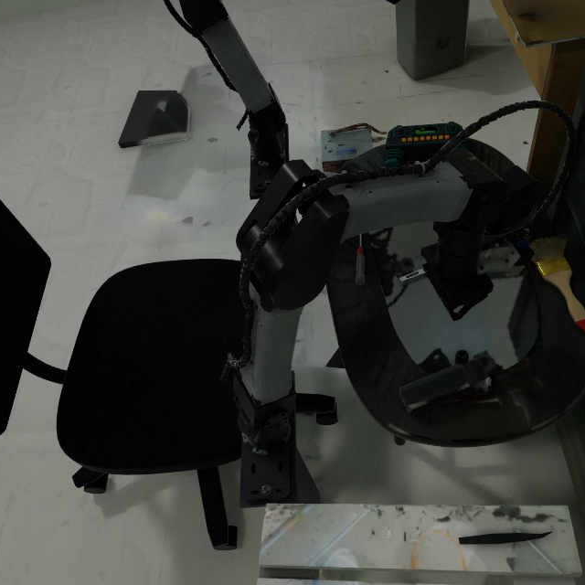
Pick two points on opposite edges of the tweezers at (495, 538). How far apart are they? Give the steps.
Real span ≈ 10.2 cm
Opposite edges: (459, 543), (552, 531)
Span in pixels = √((552 - 459)² + (543 - 531)²) = 94 px
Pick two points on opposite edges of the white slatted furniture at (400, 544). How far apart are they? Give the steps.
Real span ≈ 35.2 cm
Opposite edges: (260, 544), (576, 544)
Span in pixels = 576 - 260 = 316 px
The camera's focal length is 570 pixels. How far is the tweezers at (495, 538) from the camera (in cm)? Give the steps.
Depth = focal length · real span / span in pixels = 570 · 10.2 / 94 = 61.9 cm
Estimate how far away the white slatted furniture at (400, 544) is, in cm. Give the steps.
Depth = focal length · real span / span in pixels = 570 · 35.2 / 316 = 63.5 cm
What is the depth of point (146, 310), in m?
1.217
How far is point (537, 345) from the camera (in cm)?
90.0
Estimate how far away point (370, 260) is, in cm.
105.1
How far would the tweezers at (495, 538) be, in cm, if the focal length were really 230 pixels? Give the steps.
Depth = focal length · real span / span in pixels = 230 · 10.2 / 94 = 25.0 cm
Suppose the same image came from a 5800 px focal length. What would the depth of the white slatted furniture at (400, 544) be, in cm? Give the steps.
Depth = focal length · real span / span in pixels = 5800 · 35.2 / 316 = 646.1 cm
